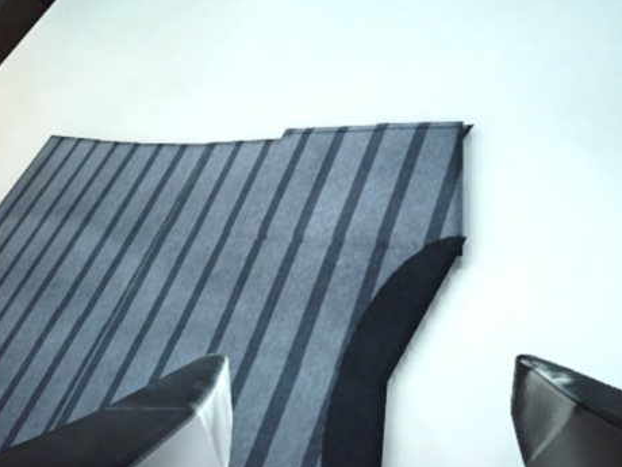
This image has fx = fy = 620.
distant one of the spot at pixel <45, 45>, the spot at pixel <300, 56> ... The spot at pixel <45, 45>.
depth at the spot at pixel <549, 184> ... 12 inches.
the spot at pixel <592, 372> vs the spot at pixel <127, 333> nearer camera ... The spot at pixel <592, 372>.
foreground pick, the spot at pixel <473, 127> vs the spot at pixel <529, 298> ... The spot at pixel <529, 298>.
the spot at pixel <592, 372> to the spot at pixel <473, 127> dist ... 6 inches.
